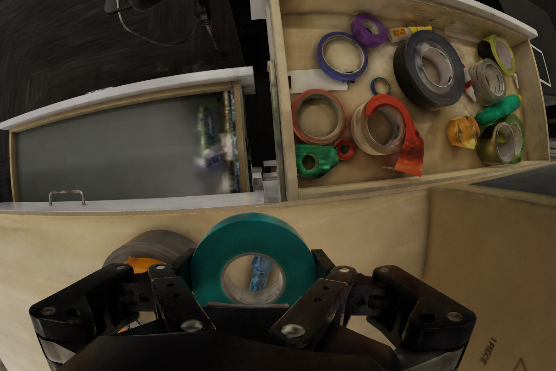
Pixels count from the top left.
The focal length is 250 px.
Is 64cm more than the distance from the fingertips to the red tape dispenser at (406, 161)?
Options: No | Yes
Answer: Yes
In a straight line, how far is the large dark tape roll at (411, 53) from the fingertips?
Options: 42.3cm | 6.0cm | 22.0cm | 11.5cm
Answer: 42.3cm
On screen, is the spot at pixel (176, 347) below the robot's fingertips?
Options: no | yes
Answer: yes
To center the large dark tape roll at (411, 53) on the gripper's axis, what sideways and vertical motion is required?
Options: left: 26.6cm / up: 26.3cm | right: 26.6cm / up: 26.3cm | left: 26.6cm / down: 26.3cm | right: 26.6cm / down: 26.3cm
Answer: right: 26.6cm / up: 26.3cm
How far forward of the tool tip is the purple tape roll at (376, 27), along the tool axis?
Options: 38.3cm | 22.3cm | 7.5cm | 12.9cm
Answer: 22.3cm
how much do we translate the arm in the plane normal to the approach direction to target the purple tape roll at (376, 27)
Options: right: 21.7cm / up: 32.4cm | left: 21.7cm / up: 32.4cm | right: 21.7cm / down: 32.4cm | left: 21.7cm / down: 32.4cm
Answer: right: 21.7cm / up: 32.4cm
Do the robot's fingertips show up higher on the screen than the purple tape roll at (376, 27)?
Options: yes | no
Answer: no
